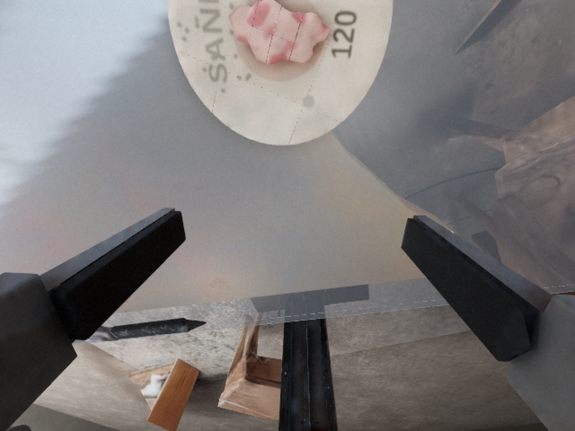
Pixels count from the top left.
Looking at this frame, how far are the fingertips from the dark pointed knife, in millimetres? Reply in plain English. Measured from the fingertips, the dark pointed knife is 200 mm away.
Measure the gap from the fingertips to the round cream disc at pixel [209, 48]. Report lengths in millimetres. Reply in plain English. The gap between the jaw tips and the round cream disc is about 89 mm.
The spot at pixel [221, 32], left of the hand or right of it? Reply in plain English. The spot at pixel [221, 32] is positioned to the gripper's left.
How far should I advance the hand so its fingertips are level with the spot at pixel [221, 32], in millimetres? Reply in plain English. The fingertips would draw even with the spot at pixel [221, 32] after a forward move of 41 mm.
Range to the spot at pixel [291, 103], in millimetres? Reply in plain English. The distance from the camera to the spot at pixel [291, 103] is 111 mm.
how much do i slide the jaws over and up or down so they're lined up on the spot at pixel [226, 27]
Report lengths in millimetres. Reply in plain English. The in-plane displacement between the gripper axis and the spot at pixel [226, 27] amounts to 29 mm left and 75 mm up.
How far in front of the end effector tip, along its axis, is the spot at pixel [226, 27], in millimetres? Reply in plain English. Along the gripper's pointing direction, the spot at pixel [226, 27] lies ahead of the fingertips by 41 mm.
State the up/down offset of the spot at pixel [291, 103] from the gripper's pointing line in the gripper frame. Report lengths in millimetres. Reply in plain English. From the hand camera's perspective, the spot at pixel [291, 103] is offset from the gripper centerline by 46 mm up.
